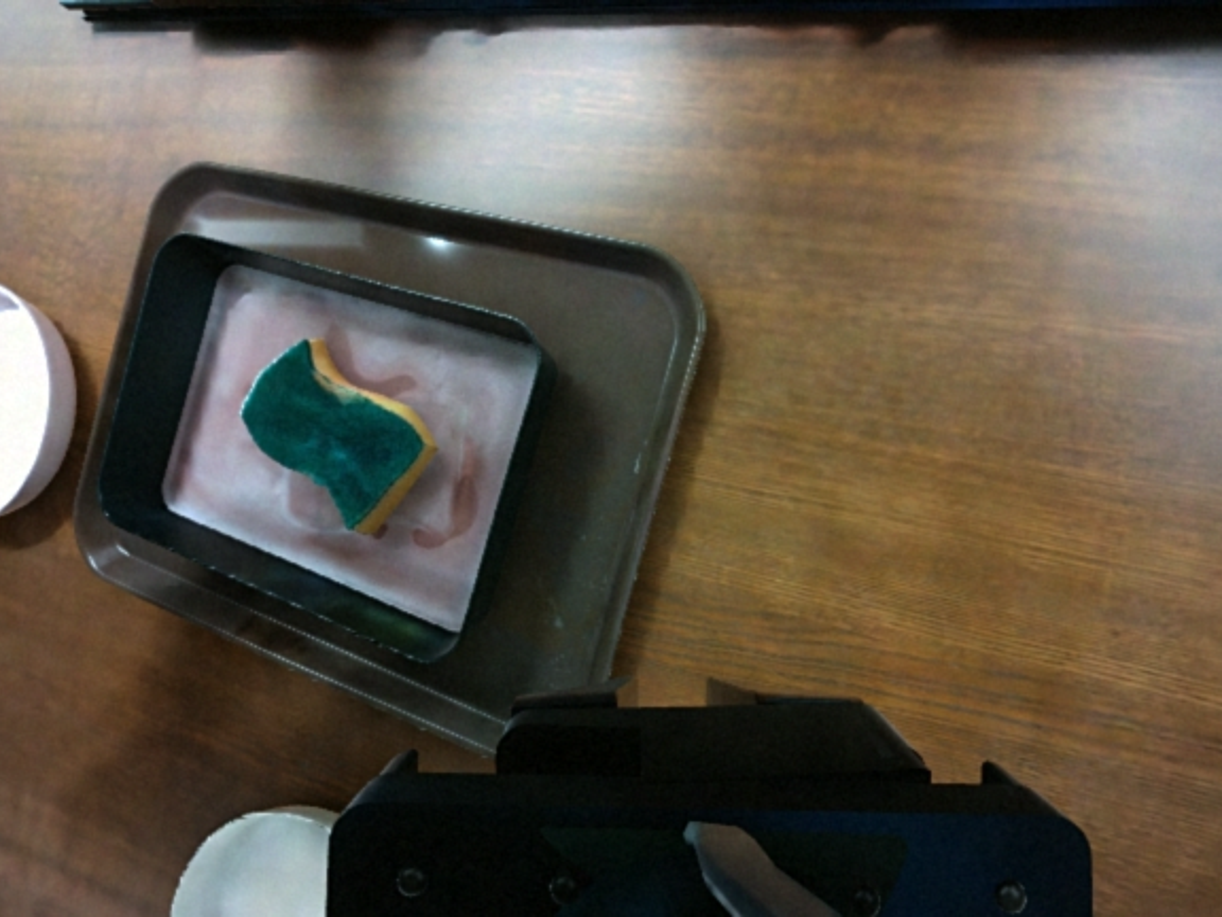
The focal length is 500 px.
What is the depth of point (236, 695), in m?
0.342
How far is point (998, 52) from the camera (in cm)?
25.0
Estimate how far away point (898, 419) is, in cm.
25.5
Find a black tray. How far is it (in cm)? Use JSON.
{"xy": [215, 315], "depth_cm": 33.6}
